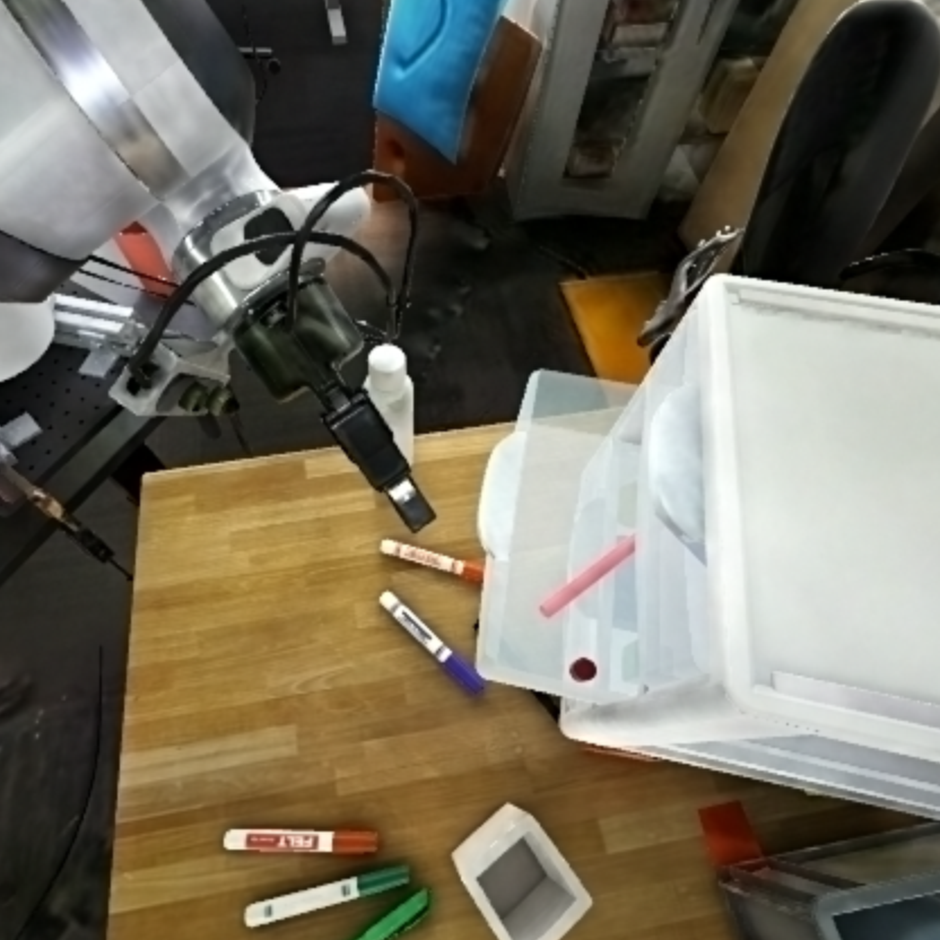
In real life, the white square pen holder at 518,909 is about 10.1 cm long.
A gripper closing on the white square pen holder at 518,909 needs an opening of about 6.6 cm.
